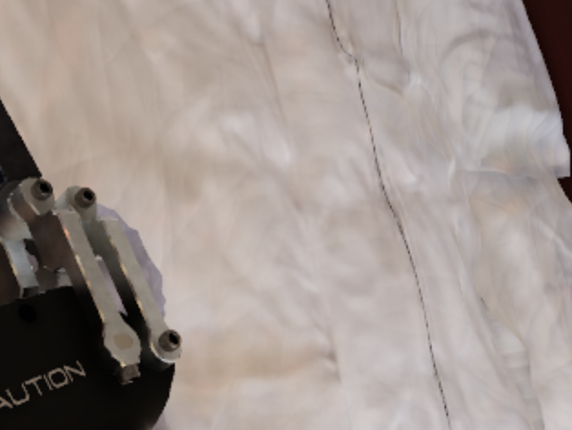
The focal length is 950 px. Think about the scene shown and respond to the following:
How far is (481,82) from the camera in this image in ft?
6.878

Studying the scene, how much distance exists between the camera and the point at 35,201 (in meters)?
0.234

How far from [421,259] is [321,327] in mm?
284

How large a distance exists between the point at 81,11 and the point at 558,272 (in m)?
1.190

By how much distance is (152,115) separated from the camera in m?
1.314

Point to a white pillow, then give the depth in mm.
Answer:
(450, 11), 2133 mm

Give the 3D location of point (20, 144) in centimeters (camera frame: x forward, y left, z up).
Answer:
(24.3, 6.9, 1.8)

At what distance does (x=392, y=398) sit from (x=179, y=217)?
436mm

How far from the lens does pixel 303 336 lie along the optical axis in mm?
1398

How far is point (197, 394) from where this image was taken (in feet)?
3.900

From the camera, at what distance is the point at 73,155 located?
116.4cm

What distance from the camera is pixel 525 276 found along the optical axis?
75.52 inches

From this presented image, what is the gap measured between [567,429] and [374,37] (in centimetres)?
81.3

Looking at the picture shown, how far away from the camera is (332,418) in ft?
4.476

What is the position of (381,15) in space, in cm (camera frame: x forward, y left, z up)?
(186.8, -17.8, 37.8)
